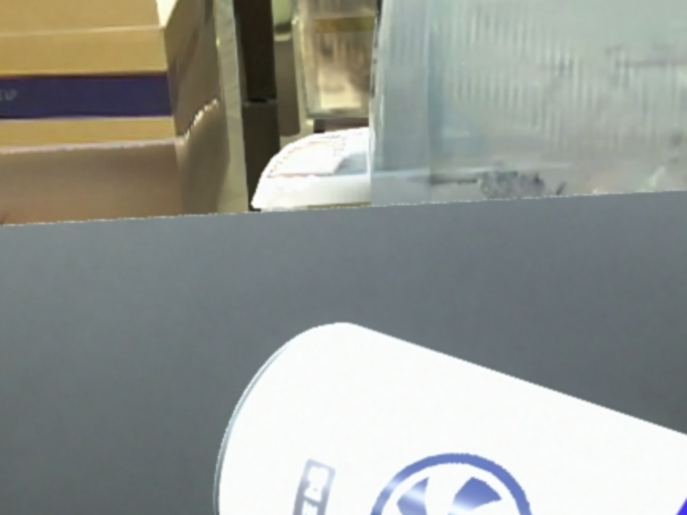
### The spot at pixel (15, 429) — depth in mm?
about 494 mm

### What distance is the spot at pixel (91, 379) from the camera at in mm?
about 520 mm

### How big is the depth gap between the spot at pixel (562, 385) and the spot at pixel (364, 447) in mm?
about 209 mm

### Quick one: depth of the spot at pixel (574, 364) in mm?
about 508 mm

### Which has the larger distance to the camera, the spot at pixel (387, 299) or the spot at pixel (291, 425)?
the spot at pixel (387, 299)

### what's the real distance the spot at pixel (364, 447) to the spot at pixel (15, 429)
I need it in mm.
about 235 mm

